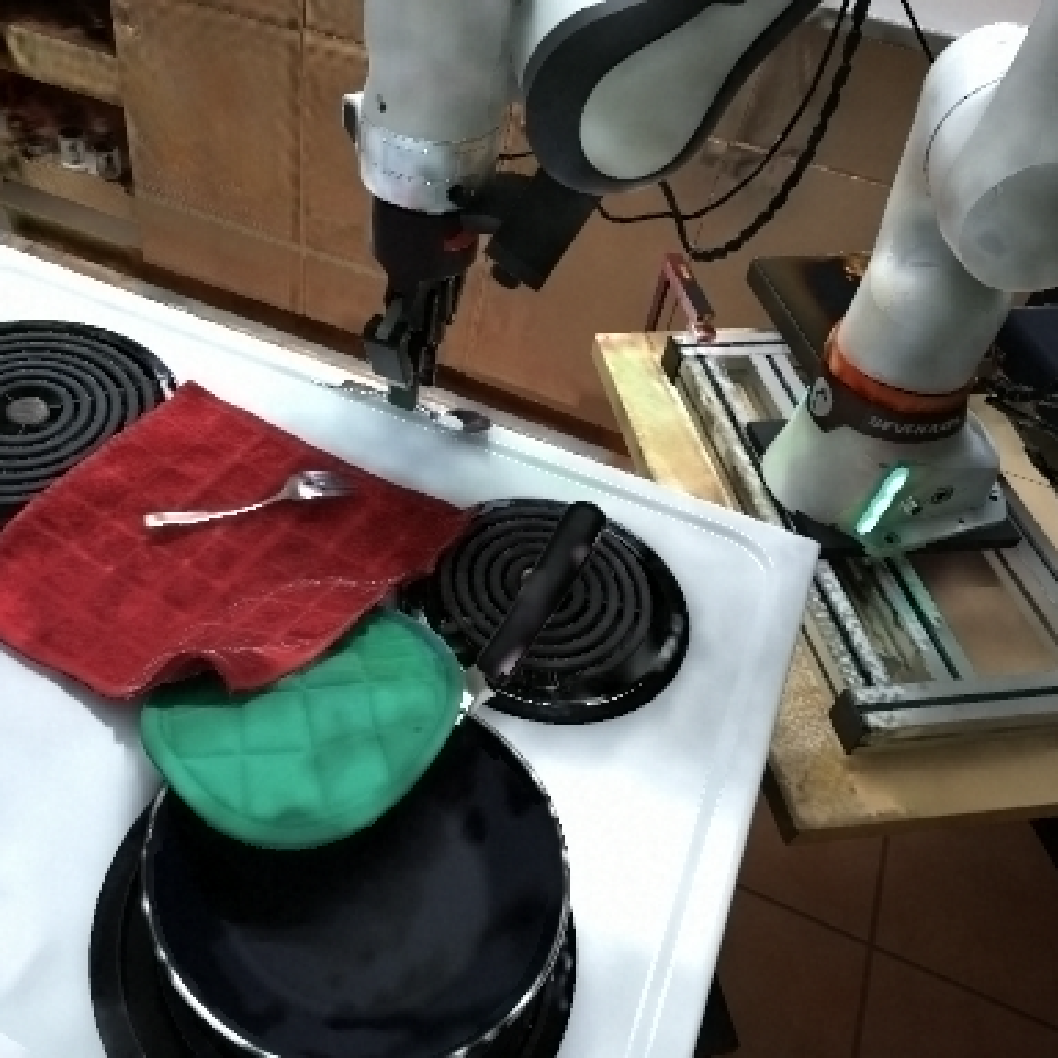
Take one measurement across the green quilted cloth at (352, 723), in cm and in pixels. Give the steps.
Physical size: about 16.4 cm
Edge pixels: (173, 789), (462, 684)
Apparent size = sqrt((462 - 173)^2 + (789 - 684)^2) = 307 px
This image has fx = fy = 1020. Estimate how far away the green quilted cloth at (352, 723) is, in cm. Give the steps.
Depth = focal length * physical size / apparent size = 1020 * 16.4 / 307 = 54.5 cm
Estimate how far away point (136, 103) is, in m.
2.023
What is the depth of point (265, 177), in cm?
201.6
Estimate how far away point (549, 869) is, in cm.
51.5
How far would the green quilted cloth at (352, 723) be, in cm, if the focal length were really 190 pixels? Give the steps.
Depth = focal length * physical size / apparent size = 190 * 16.4 / 307 = 10.1 cm
